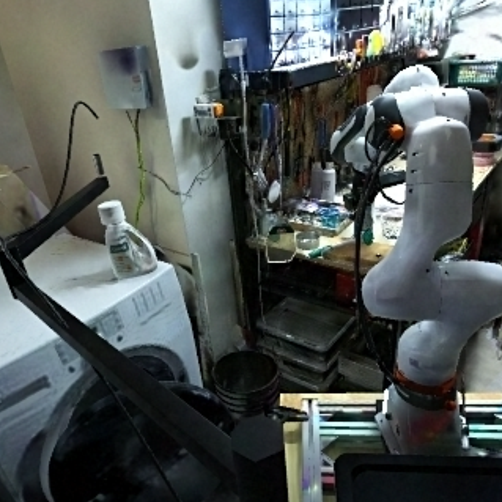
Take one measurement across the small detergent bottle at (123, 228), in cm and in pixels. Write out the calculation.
Physical size ≈ 23.5 cm
Edges: (114, 201), (139, 276)
Size in the image = √((139 - 114)² + (276 - 201)²) = 79 px
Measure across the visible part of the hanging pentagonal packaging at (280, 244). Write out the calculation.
Physical size ≈ 16.1 cm
Edges: (280, 215), (280, 262)
Size in the image = 262 - 215 = 47 px
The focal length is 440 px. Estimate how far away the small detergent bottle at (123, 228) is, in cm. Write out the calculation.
Distance from the camera = focal length × physical size / size in the image = 440 × 23.5 / 79 = 130.9 cm
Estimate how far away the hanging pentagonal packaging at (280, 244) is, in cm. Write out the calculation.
Distance from the camera = focal length × physical size / size in the image = 440 × 16.1 / 47 = 150.7 cm
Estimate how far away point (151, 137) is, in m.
1.377
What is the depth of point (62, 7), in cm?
136.8
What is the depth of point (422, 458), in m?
0.731
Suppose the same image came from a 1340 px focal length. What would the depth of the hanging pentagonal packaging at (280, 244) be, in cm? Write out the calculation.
Distance from the camera = focal length × physical size / size in the image = 1340 × 16.1 / 47 = 459.0 cm
